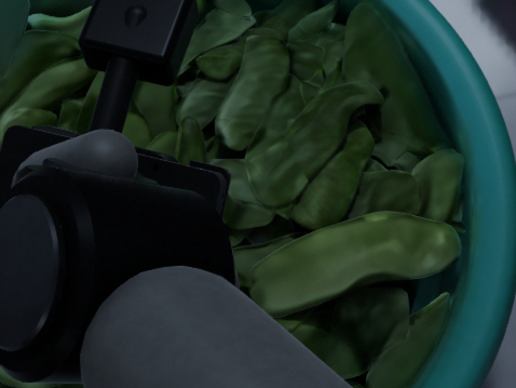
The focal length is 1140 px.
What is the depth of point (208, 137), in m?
0.667
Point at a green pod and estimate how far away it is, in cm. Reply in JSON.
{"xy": [364, 250], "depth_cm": 61.8}
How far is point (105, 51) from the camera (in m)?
0.491
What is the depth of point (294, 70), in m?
0.699
